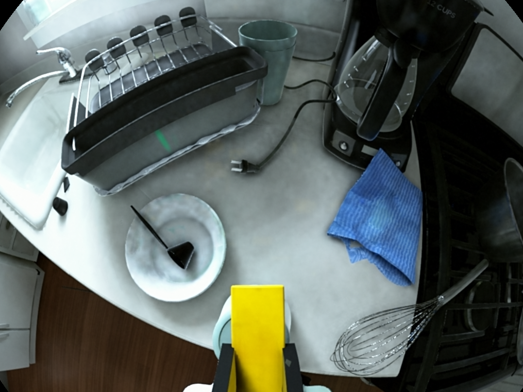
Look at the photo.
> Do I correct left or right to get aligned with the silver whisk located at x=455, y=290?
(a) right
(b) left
a
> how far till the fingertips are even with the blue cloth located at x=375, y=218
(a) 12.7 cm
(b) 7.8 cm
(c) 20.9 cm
c
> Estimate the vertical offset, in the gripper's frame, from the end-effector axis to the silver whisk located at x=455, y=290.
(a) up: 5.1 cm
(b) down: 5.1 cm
b
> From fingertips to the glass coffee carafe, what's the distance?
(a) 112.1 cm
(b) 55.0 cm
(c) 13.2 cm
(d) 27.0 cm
d
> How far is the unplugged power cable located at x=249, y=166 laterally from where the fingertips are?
left: 1.9 cm
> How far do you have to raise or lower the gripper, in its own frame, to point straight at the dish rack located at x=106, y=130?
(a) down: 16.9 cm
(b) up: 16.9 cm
b
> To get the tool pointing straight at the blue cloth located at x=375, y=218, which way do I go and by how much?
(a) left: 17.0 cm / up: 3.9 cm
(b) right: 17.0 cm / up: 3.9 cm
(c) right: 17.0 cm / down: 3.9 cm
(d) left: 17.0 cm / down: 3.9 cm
b
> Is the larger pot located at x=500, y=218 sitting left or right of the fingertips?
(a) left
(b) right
b
